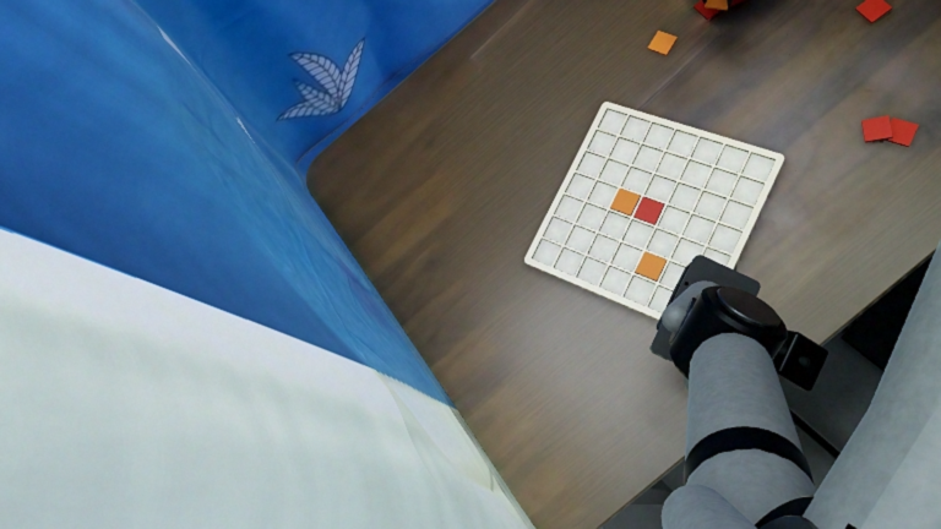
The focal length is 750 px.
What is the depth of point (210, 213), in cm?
56.9
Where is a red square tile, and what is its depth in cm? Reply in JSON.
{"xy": [872, 6], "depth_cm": 82.4}
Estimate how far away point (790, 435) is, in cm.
39.4
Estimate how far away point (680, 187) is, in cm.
83.7
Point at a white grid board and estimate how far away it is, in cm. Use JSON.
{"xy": [708, 208], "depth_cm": 81.9}
